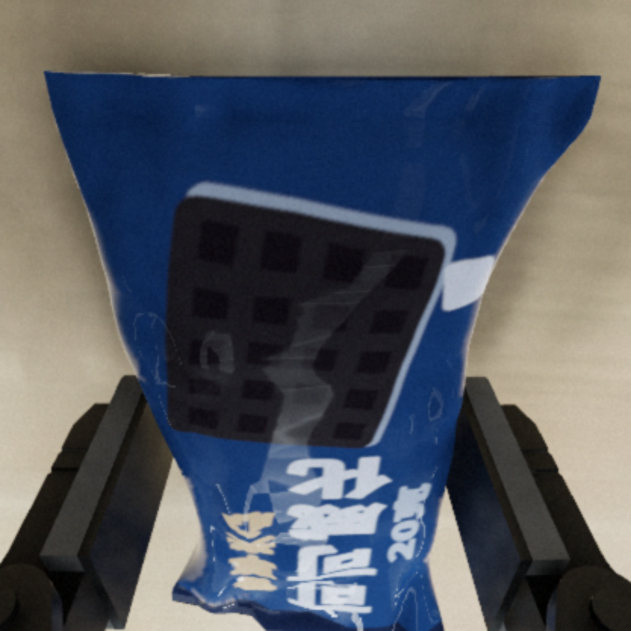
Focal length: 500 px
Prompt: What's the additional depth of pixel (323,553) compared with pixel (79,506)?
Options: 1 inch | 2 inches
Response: 1 inch

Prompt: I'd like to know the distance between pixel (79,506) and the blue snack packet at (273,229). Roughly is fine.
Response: 2 inches.

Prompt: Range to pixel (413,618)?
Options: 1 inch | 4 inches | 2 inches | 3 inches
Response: 4 inches

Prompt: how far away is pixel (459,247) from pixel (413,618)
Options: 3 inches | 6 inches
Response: 3 inches

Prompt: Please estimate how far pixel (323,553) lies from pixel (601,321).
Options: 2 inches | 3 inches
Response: 3 inches

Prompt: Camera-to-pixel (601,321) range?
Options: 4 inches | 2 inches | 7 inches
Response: 4 inches

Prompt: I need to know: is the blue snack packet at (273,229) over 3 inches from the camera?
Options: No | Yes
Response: No

